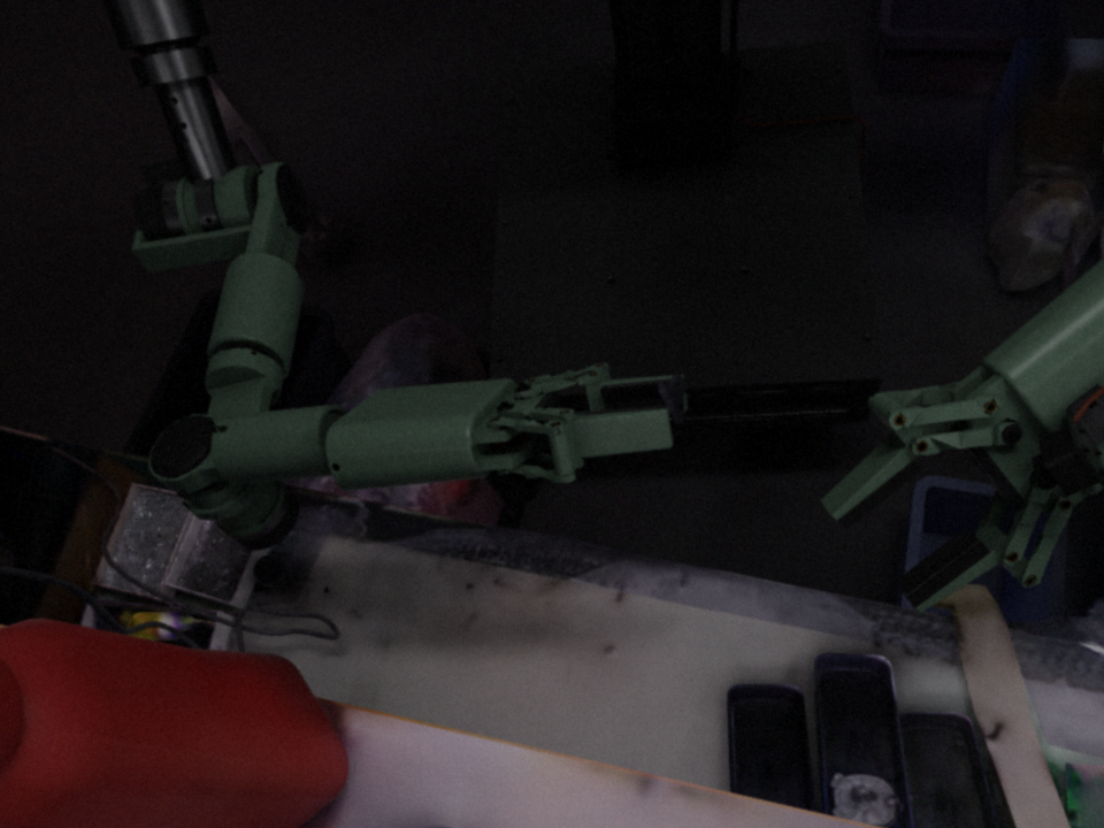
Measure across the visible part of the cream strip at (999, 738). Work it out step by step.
True size ≈ 4.3 cm
Edge pixels: (980, 745), (1033, 727)
Size in the image = √((1033 - 980)² + (745 - 727)²) = 56 px
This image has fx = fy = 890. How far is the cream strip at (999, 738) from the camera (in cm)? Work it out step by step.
Distance = focal length × true size / size in the image = 890 × 4.3 / 56 = 68.3 cm
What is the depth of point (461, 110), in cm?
188.6
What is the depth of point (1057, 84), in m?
1.507
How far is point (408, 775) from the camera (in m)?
0.300
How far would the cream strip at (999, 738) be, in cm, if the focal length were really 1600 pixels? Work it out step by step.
Distance = focal length × true size / size in the image = 1600 × 4.3 / 56 = 122.9 cm
